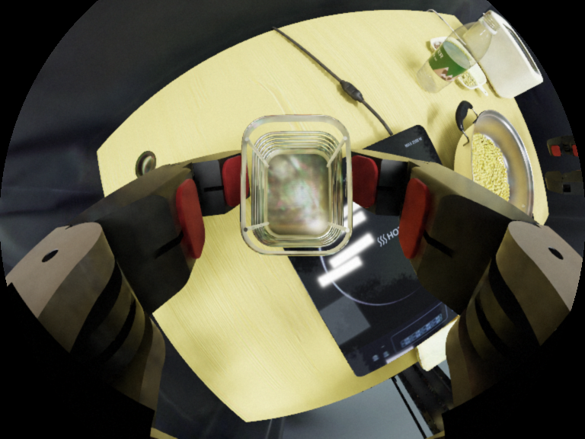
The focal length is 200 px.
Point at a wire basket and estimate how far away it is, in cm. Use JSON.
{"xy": [313, 195], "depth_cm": 22.0}
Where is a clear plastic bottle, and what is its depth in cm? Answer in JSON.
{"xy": [434, 74], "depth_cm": 23.5}
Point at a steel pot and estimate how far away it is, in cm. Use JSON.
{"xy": [515, 168], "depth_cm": 25.4}
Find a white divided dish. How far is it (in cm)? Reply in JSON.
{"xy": [465, 86], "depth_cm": 27.1}
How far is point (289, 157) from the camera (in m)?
0.22
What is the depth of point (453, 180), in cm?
6.7
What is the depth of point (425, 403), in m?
0.36
